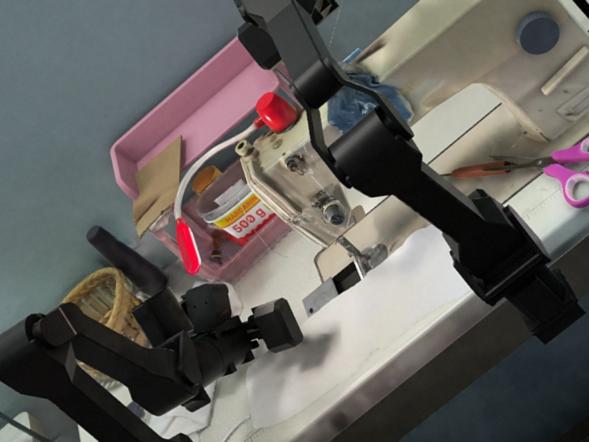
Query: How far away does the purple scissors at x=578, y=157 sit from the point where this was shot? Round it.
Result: Estimated at 2.1 m.
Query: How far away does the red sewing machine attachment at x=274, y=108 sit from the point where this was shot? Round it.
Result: Estimated at 2.2 m.
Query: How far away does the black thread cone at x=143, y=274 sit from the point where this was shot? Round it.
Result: Estimated at 2.6 m.
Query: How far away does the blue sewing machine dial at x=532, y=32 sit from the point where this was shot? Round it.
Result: Estimated at 2.1 m.
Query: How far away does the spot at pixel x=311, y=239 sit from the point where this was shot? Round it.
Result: Estimated at 2.2 m.
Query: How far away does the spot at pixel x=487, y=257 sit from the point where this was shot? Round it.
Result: Estimated at 1.9 m.
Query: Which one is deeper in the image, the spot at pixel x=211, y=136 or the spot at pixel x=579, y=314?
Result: The spot at pixel x=211, y=136 is the more distant one.
